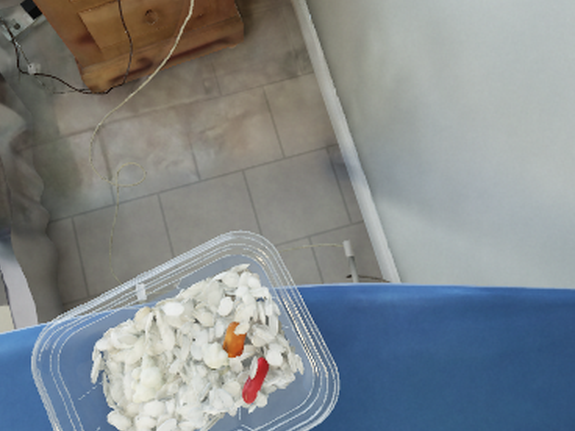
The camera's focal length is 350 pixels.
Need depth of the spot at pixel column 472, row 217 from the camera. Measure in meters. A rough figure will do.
Around 0.76 meters
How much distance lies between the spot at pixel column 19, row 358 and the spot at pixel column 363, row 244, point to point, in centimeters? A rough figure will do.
Around 111 centimeters
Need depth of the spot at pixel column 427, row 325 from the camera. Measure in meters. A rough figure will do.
Around 0.31 meters
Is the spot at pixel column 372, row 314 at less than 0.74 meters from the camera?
Yes
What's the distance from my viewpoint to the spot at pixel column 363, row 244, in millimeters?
Around 1268 millimeters
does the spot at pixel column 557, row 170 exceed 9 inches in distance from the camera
Yes
